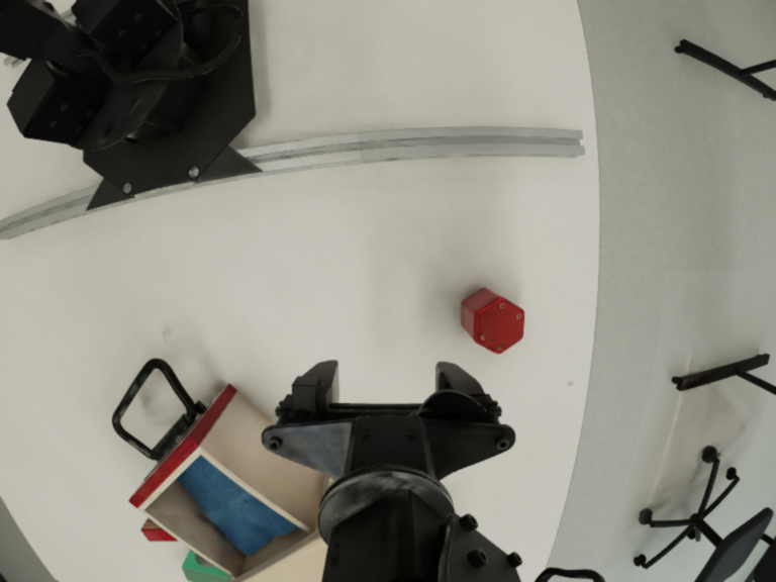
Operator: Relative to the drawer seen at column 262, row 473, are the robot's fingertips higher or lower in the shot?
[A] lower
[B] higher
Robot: [B] higher
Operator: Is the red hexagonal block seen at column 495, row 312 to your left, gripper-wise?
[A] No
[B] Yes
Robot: [A] No
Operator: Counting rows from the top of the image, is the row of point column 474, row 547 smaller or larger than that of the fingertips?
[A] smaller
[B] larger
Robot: [B] larger
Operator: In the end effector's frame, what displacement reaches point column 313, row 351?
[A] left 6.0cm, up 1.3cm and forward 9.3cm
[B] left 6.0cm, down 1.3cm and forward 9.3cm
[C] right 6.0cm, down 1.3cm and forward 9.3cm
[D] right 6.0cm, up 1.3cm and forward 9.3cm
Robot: [B] left 6.0cm, down 1.3cm and forward 9.3cm
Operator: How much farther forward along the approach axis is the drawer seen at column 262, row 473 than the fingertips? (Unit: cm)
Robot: 2.5cm
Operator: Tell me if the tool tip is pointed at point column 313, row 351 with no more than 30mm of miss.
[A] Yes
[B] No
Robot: [B] No
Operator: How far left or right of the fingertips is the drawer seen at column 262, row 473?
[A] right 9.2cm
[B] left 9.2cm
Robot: [B] left 9.2cm
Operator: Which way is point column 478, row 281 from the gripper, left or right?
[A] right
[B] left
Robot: [A] right
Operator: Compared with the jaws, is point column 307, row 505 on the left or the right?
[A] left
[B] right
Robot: [A] left
